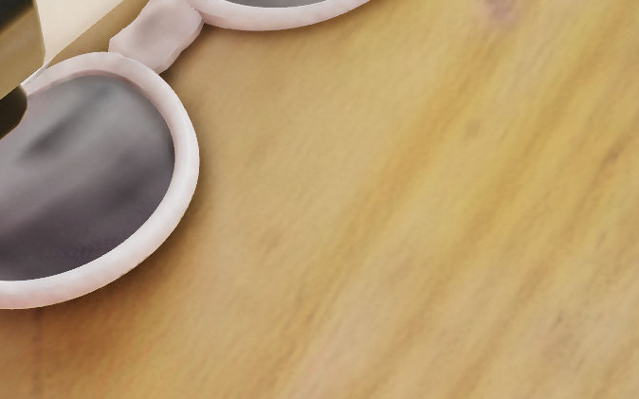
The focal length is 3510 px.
(1) Pixel (233, 7) is how far from the camera, in m?
Solution: 0.539
(2) Find the distance between pixel (54, 98) and the camera. In m, please.
Solution: 0.538
(3) Depth reading at pixel (38, 313), in m?
Solution: 0.524
(4) Work out how far pixel (416, 48) is from pixel (233, 7). In m, please.
Solution: 0.032
(5) What's the camera depth reading for pixel (283, 110), in m?
Solution: 0.528
